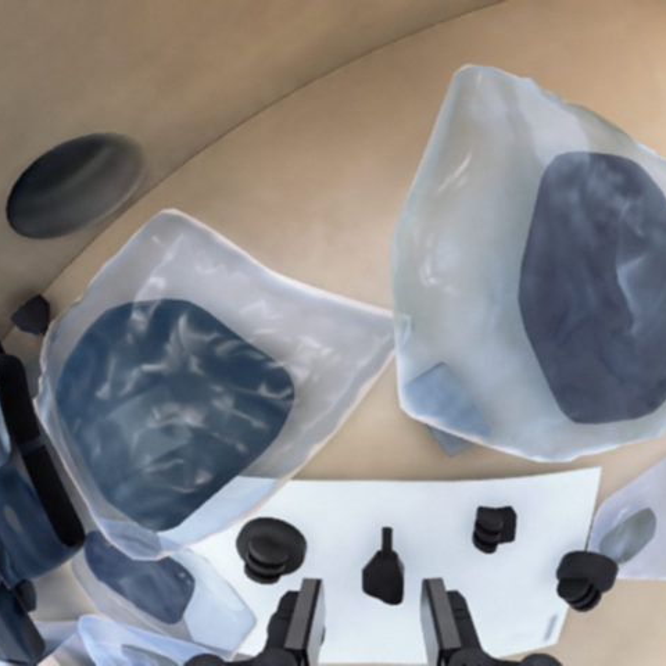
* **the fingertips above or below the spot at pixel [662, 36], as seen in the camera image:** below
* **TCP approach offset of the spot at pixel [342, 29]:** 9 millimetres
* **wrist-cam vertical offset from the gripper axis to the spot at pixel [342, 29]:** 201 millimetres up
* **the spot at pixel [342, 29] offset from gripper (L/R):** 10 millimetres left
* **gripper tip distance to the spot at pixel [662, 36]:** 291 millimetres
